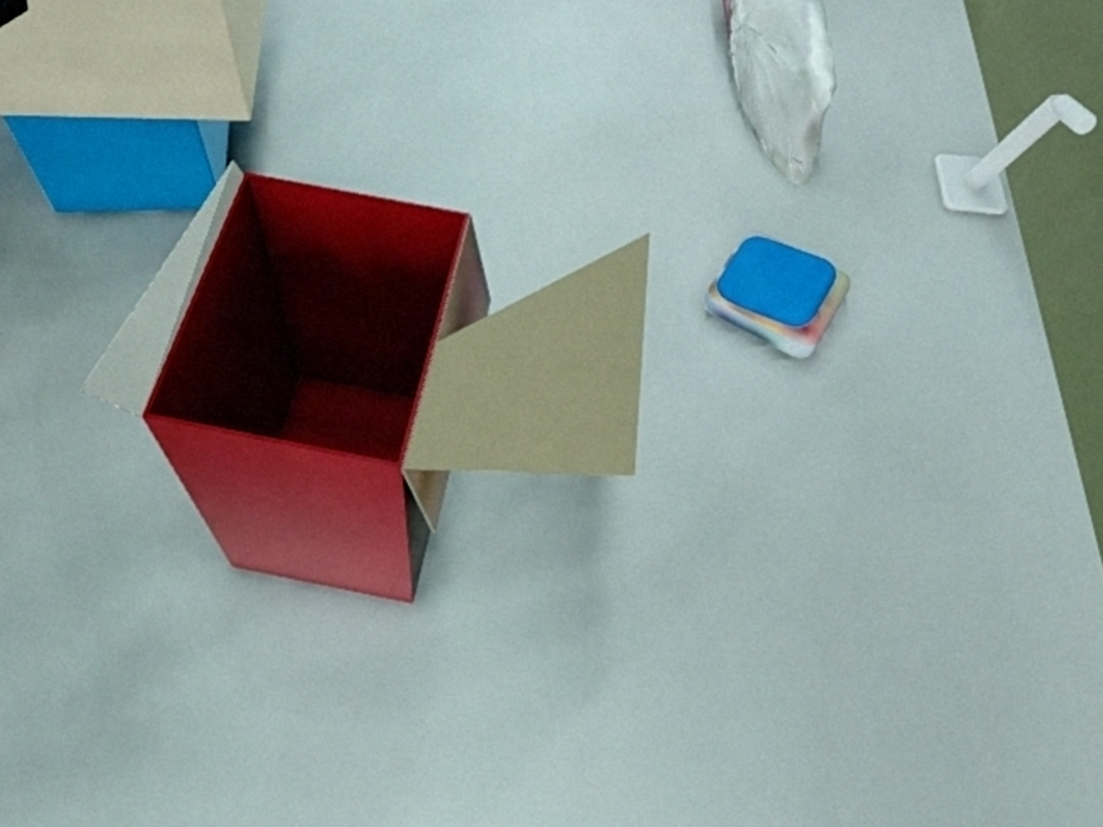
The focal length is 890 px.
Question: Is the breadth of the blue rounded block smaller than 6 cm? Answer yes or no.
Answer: no

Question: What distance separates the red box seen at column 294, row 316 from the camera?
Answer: About 75.6 cm from the camera.

